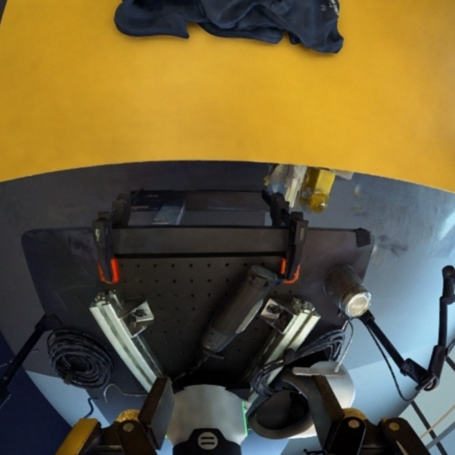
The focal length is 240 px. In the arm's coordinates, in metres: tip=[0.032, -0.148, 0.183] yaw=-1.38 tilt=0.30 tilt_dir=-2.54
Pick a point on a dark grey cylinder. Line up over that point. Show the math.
Dark grey cylinder: pixel (218, 328)
Where the gripper would land: (218, 237)
Error right in the image ≈ -0.006 m
Error up in the image ≈ -0.124 m
Image right, in the arm's axes = (cos(yaw), sin(yaw)) = (cos(-1.38), sin(-1.38)) = (0.190, -0.982)
Image up, in the arm's axes = (-sin(yaw), cos(yaw)) = (0.982, 0.190)
Move = error right · image right + error up · image up = -0.006 · (0.190, -0.982) + (-0.124) · (0.982, 0.190) = (-0.123, -0.018) m
New position = tip + move = (0.032, -0.148) + (-0.123, -0.018) = (-0.091, -0.166) m
Length of the move = √((-0.123)² + (-0.018)²) = 0.124 m
Already lined up (within 0.02 m)? 0.124 ≥ 0.02, so no
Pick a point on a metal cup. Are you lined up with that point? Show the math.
Metal cup: pixel (334, 284)
Where the gripper would land: (218, 237)
Error right in the image ≈ 0.179 m
Error up in the image ≈ -0.074 m
Image right, in the arm's axes = (cos(yaw), sin(yaw)) = (cos(-1.38), sin(-1.38)) = (0.190, -0.982)
Image up, in the arm's axes = (-sin(yaw), cos(yaw)) = (0.982, 0.190)
Move = error right · image right + error up · image up = 0.179 · (0.190, -0.982) + (-0.074) · (0.982, 0.190) = (-0.039, -0.190) m
New position = tip + move = (0.032, -0.148) + (-0.039, -0.190) = (-0.007, -0.338) m
Length of the move = √((-0.039)² + (-0.190)²) = 0.194 m
Lined up (within 0.02 m)? 0.194 ≥ 0.02, so no
